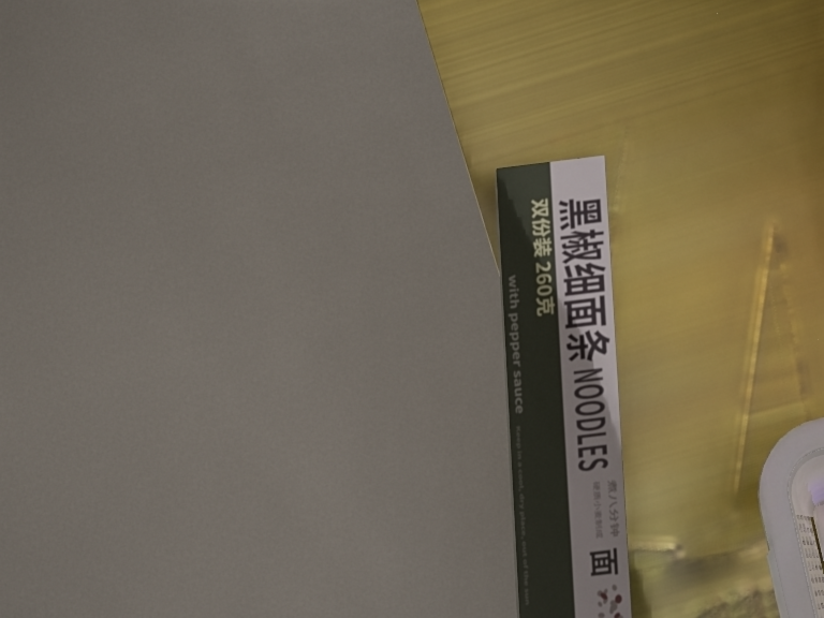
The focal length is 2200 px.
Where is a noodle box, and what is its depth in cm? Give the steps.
Position in the image: (575, 254)
Opposite edges: (505, 392), (617, 386)
Size in the image = √((617 − 505)² + (392 − 386)²) = 112 px
Actual size ≈ 6.2 cm
Distance from the camera = focal length × actual size ÷ size in the image = 2200 × 6.2 ÷ 112 = 121.8 cm
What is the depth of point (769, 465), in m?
1.132
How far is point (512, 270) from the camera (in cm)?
122.5
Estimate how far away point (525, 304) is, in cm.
122.2
